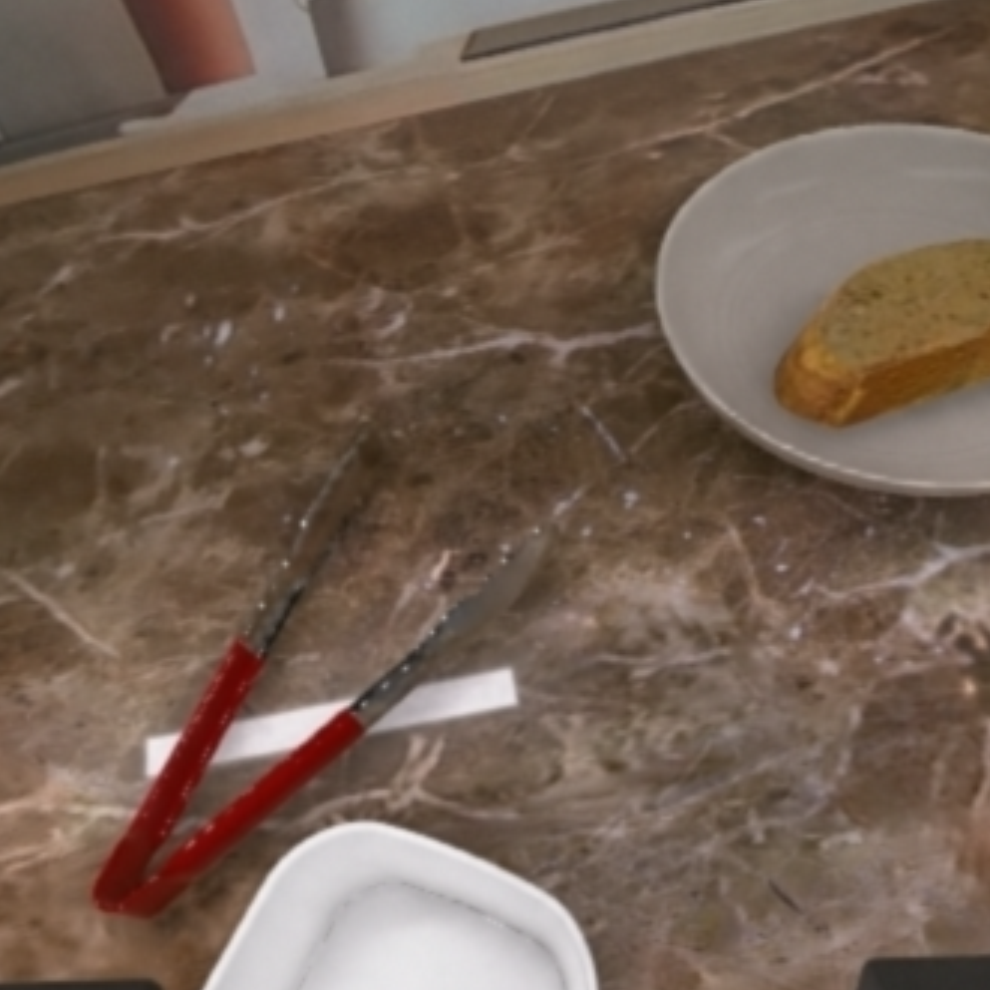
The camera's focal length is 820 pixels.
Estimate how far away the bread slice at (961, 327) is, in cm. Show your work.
Actual size ≈ 7.3 cm
Edges: (935, 245), (979, 382)
Size in pixels = √((979 − 935)² + (382 − 245)²) = 144 px
Depth = focal length × actual size ÷ size in pixels = 820 × 7.3 ÷ 144 = 41.6 cm
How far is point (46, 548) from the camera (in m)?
0.418
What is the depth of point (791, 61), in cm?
56.1
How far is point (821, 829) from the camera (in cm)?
32.3
